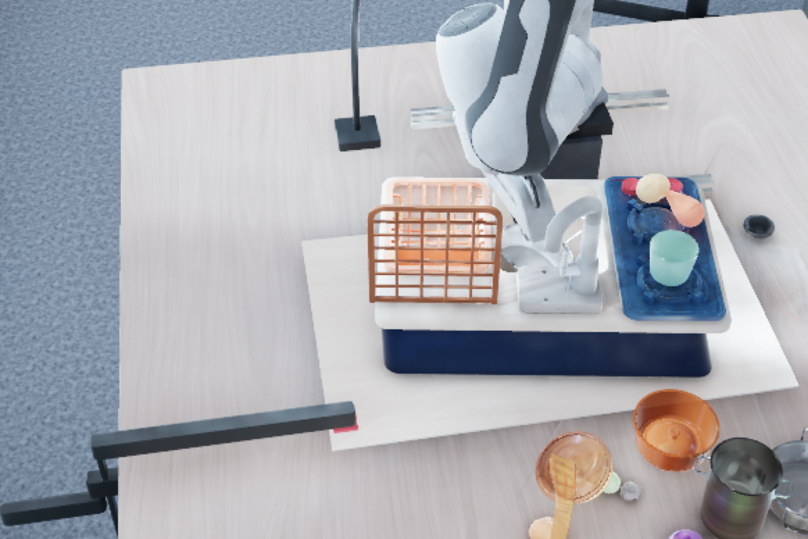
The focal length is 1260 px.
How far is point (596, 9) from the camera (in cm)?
324.1
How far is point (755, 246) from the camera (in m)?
1.64
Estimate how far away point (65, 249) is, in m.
2.65
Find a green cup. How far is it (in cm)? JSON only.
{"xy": [665, 263], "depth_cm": 137.8}
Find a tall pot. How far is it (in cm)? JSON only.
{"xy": [744, 502], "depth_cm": 124.8}
